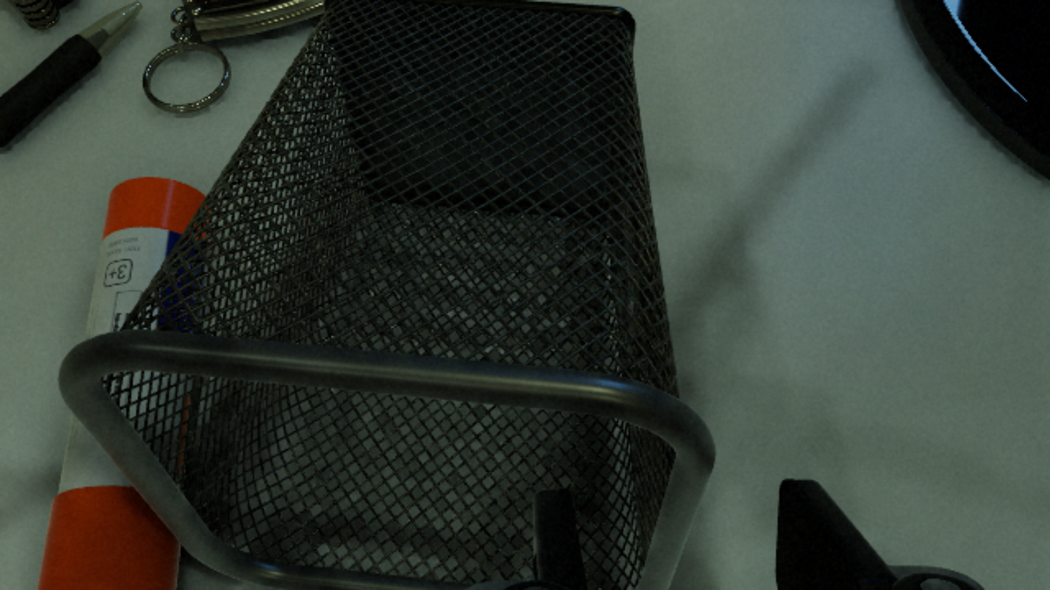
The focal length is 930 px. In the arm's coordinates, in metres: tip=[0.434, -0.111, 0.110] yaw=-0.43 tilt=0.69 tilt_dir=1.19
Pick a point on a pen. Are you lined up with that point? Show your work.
Pen: at (92, 46)
Where the gripper would land, going straight down: (661, 548)
Error right in the image ≈ -0.154 m
Error up in the image ≈ 0.157 m
Image right, in the arm's axes = (cos(yaw), sin(yaw)) = (cos(-0.43), sin(-0.43)) = (0.909, -0.417)
Image up, in the arm's axes = (-sin(yaw), cos(yaw)) = (0.417, 0.909)
Move = error right × image right + error up × image up = -0.154 × (0.909, -0.417) + 0.157 × (0.417, 0.909) = (-0.075, 0.207) m
New position = tip + move = (0.434, -0.111) + (-0.075, 0.207) = (0.359, 0.096) m
Length of the move = √((-0.075)² + 0.207²) = 0.220 m
Lined up (within 0.02 m)? 0.220 ≥ 0.02, so no
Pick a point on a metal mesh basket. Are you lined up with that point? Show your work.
Metal mesh basket: at (524, 120)
Where the gripper would land, going straight down: (661, 548)
Error right in the image ≈ -0.024 m
Error up in the image ≈ 0.106 m
Image right, in the arm's axes = (cos(yaw), sin(yaw)) = (cos(-0.43), sin(-0.43)) = (0.909, -0.417)
Image up, in the arm's axes = (-sin(yaw), cos(yaw)) = (0.417, 0.909)
Move = error right × image right + error up × image up = -0.024 × (0.909, -0.417) + 0.106 × (0.417, 0.909) = (0.022, 0.106) m
New position = tip + move = (0.434, -0.111) + (0.022, 0.106) = (0.456, -0.005) m
Length of the move = √(0.022² + 0.106²) = 0.108 m
Lined up (within 0.02 m)? 0.108 ≥ 0.02, so no
